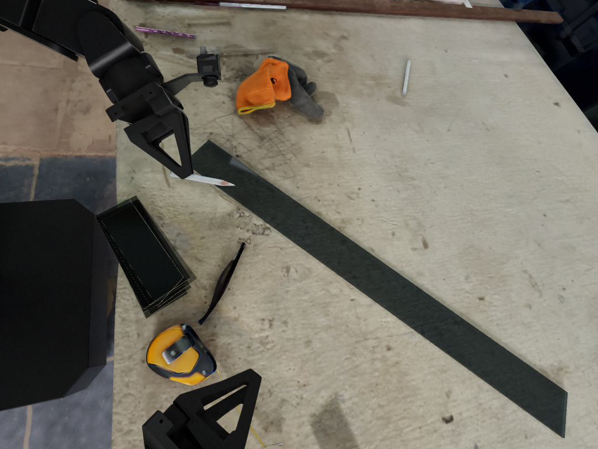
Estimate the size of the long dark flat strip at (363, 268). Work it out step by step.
Real span ≈ 73.6 cm
Edge pixels: (198, 148), (565, 415)
Span in the image = √((565 − 198)² + (415 − 148)²) = 454 px
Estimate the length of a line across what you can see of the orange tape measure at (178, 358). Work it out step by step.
Real span ≈ 7.7 cm
Edge pixels: (160, 333), (197, 383)
Span in the image = √((197 − 160)² + (383 − 333)²) = 62 px
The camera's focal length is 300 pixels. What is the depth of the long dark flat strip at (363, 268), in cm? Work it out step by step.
Depth = focal length × real span ÷ span in the image = 300 × 73.6 ÷ 454 = 48.6 cm
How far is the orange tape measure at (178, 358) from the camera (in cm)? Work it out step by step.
Depth = focal length × real span ÷ span in the image = 300 × 7.7 ÷ 62 = 37.3 cm
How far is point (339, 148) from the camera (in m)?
0.607
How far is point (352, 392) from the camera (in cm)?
42.5
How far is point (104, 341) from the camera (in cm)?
103.2
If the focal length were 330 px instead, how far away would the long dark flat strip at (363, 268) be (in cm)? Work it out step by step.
Depth = focal length × real span ÷ span in the image = 330 × 73.6 ÷ 454 = 53.5 cm
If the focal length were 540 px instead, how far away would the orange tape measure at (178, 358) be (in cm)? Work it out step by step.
Depth = focal length × real span ÷ span in the image = 540 × 7.7 ÷ 62 = 67.1 cm
